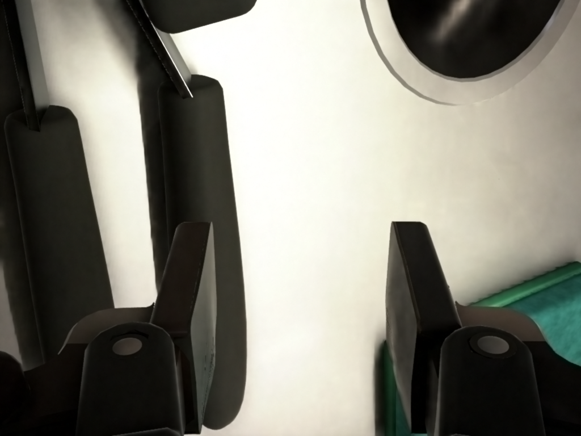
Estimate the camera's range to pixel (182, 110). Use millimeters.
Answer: The camera is 171 mm from pixel (182, 110).
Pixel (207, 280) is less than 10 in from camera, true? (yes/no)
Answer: yes
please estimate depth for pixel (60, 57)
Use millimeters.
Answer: Roughly 168 mm.
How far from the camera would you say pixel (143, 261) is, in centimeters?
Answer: It's 20.2 cm away.
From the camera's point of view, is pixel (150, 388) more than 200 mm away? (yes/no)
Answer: no
